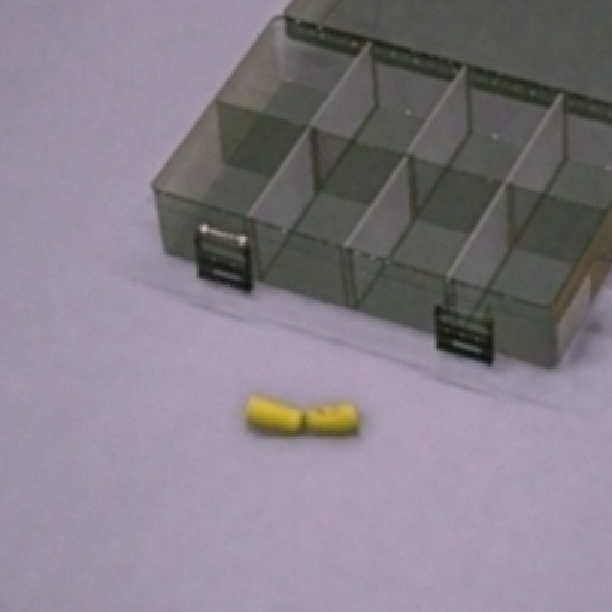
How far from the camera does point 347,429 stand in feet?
4.717

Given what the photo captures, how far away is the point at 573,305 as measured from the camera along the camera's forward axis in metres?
1.451

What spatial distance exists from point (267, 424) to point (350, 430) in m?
0.035

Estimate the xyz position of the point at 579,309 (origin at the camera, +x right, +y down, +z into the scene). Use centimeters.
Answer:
(11.9, 0.2, 146.2)

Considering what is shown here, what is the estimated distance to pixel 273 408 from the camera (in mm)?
1441

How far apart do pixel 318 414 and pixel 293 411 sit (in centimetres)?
1.1

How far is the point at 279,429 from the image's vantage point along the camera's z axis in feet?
4.733

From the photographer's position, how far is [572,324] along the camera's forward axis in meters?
1.458

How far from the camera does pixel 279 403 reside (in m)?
1.445

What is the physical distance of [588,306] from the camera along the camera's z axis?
58.02 inches

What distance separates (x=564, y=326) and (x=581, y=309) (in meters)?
0.020

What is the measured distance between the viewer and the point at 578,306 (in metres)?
1.458

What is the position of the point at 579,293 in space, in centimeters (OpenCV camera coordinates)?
(11.8, -0.5, 145.5)
